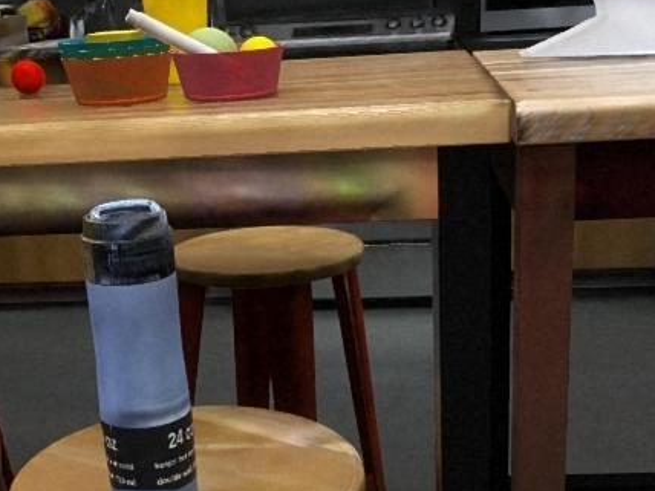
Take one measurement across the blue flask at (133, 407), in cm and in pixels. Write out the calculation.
True span ≈ 7.3 cm
Opposite edges: (99, 411), (191, 402)
Apparent span = √((191 − 99)² + (411 − 402)²) = 92 px
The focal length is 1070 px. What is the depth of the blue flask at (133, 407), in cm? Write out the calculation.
Depth = focal length × true span ÷ apparent span = 1070 × 7.3 ÷ 92 = 84.9 cm
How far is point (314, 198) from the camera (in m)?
1.04
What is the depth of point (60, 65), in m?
1.40
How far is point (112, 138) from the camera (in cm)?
102.5
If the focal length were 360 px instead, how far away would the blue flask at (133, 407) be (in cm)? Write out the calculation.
Depth = focal length × true span ÷ apparent span = 360 × 7.3 ÷ 92 = 28.6 cm
